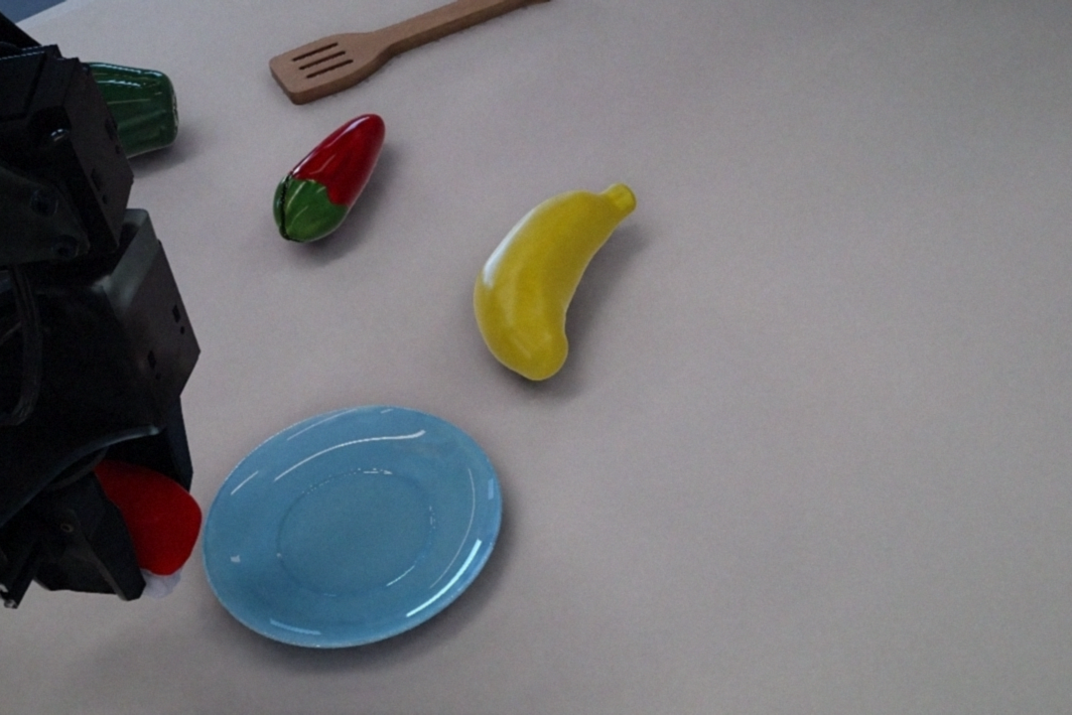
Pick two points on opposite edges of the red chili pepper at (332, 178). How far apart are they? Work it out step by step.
Real span ≈ 2.6 cm
Opposite edges: (308, 154), (355, 201)
Apparent span = √((355 − 308)² + (201 − 154)²) = 66 px
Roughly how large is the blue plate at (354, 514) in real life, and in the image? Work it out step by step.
Real span ≈ 9.4 cm
Opposite edges: (206, 575), (497, 478)
Apparent span = √((497 − 206)² + (575 − 478)²) = 307 px
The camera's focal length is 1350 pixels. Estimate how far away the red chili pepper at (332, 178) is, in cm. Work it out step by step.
Distance = focal length × real span ÷ apparent span = 1350 × 2.6 ÷ 66 = 53.2 cm
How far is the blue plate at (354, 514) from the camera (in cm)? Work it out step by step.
Distance = focal length × real span ÷ apparent span = 1350 × 9.4 ÷ 307 = 41.3 cm
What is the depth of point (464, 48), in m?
0.619
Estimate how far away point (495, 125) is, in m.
0.571
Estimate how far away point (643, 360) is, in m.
0.459
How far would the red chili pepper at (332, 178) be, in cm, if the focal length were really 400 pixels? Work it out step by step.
Distance = focal length × real span ÷ apparent span = 400 × 2.6 ÷ 66 = 15.8 cm
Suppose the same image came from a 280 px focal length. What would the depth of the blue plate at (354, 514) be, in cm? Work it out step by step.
Distance = focal length × real span ÷ apparent span = 280 × 9.4 ÷ 307 = 8.6 cm
